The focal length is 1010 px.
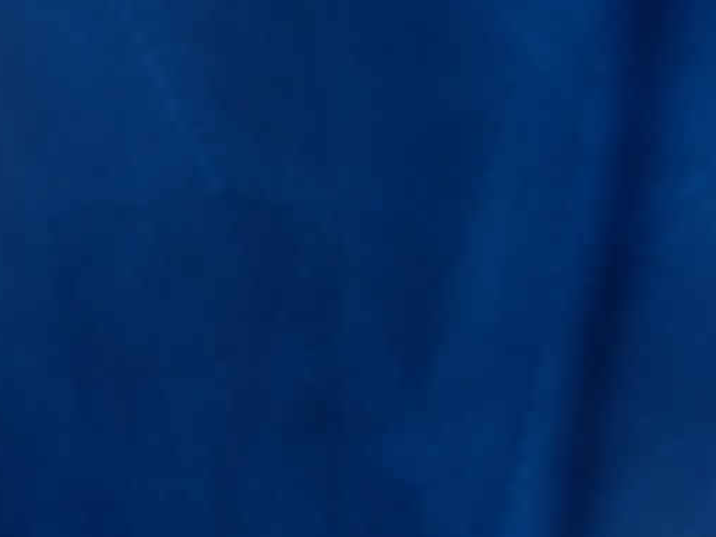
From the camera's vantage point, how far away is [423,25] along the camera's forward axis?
27mm

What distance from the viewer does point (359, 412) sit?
0.112 ft

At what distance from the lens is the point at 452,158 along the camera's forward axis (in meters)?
0.029

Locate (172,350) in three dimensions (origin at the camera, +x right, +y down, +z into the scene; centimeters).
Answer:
(-0.7, 0.3, 3.5)

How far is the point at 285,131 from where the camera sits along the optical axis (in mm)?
29

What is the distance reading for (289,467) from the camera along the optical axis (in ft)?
0.120

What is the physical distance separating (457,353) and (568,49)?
0.034 feet

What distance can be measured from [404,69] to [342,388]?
0.011 m

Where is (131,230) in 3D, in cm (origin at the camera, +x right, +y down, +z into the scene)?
(-0.8, -0.1, 3.3)

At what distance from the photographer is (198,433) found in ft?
0.121

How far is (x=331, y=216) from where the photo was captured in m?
0.030

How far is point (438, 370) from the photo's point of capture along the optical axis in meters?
0.033

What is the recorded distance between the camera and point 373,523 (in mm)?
37

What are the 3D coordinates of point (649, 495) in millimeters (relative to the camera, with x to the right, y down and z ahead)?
(10, 8, 35)

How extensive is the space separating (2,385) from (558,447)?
0.022 metres
